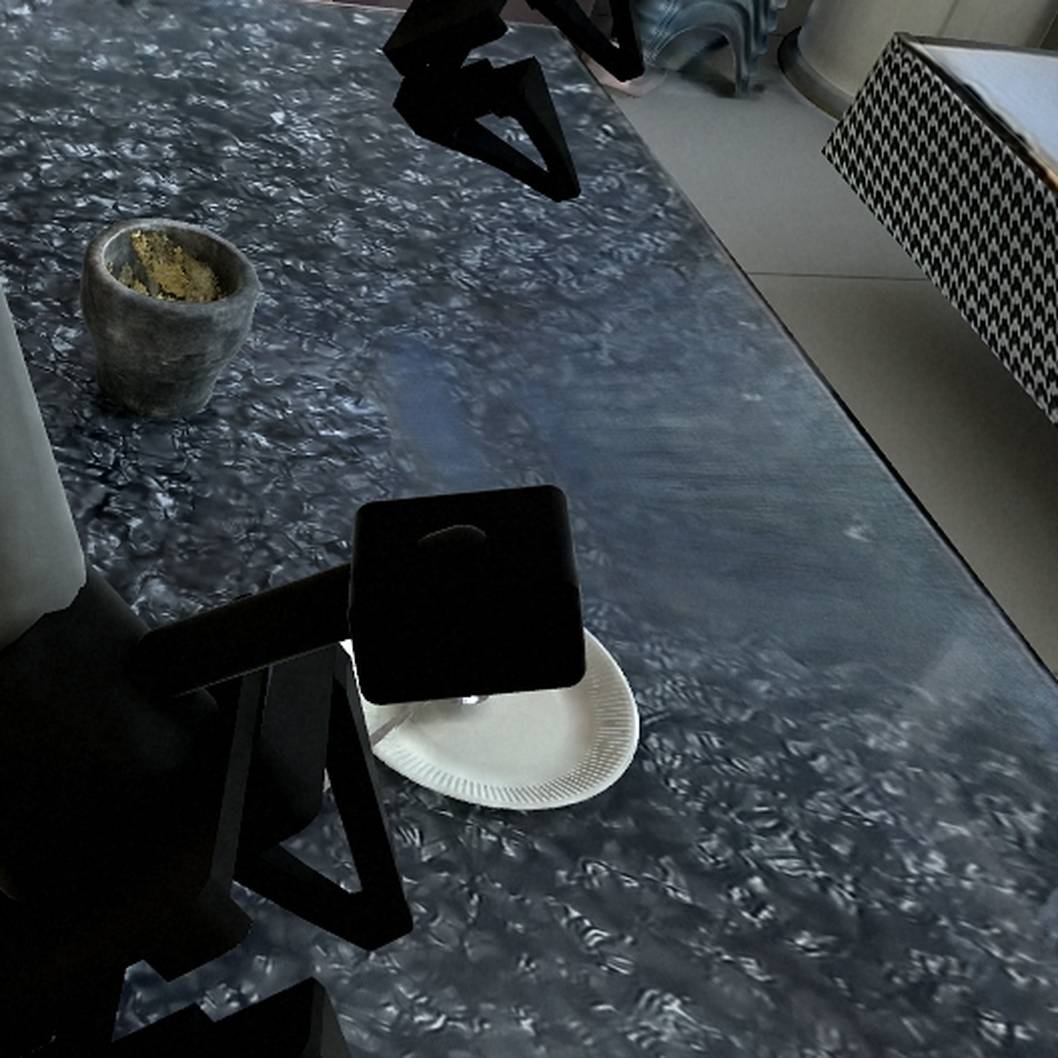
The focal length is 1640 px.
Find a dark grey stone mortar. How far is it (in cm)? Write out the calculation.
Location: (157, 337)
Edge pixels: (169, 220), (169, 418)
Apparent size = 418 − 220 = 198 px
True size ≈ 12.6 cm
Depth = focal length × true size / apparent size = 1640 × 12.6 / 198 = 104.4 cm
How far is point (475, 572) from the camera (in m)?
0.294
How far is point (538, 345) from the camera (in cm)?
124.2
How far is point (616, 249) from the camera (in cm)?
138.1
